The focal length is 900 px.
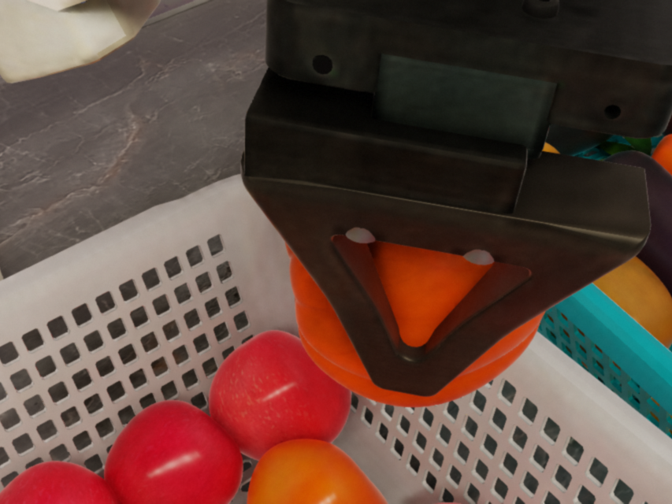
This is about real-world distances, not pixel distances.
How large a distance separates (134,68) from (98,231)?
0.178 meters

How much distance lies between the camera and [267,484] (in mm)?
340

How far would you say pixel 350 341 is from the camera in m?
0.198

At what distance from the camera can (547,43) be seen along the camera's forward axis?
5.16 inches

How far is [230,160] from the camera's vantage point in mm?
577

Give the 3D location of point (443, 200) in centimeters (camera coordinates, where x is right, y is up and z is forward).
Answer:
(1.8, 0.8, 14.7)

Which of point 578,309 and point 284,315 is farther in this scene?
point 284,315

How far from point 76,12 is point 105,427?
0.286 m

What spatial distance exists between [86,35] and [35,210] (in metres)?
0.388

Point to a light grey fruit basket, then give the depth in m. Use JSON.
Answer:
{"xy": [261, 243], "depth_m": 0.393}

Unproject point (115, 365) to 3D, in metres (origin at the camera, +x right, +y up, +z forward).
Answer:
(-0.091, -0.047, 0.375)

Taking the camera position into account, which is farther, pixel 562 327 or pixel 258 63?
pixel 258 63

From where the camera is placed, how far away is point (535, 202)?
149mm

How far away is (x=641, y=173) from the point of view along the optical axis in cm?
15.6

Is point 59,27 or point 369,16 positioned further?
point 59,27

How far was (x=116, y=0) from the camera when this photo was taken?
0.617 feet

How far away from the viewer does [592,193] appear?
0.497ft

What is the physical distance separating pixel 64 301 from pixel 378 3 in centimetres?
25.0
